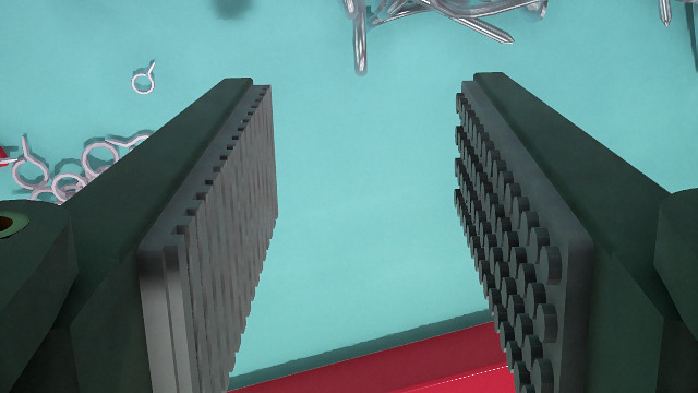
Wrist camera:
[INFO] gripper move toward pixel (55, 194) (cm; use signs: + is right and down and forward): (-7.3, 2.7, 5.6)
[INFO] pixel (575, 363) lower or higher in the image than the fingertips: lower
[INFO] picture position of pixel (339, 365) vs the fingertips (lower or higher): lower
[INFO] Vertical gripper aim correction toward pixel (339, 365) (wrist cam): down
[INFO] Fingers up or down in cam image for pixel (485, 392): down
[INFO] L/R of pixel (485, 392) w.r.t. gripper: right
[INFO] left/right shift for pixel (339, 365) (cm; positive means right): -0.6
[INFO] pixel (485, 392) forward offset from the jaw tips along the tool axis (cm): 6.3
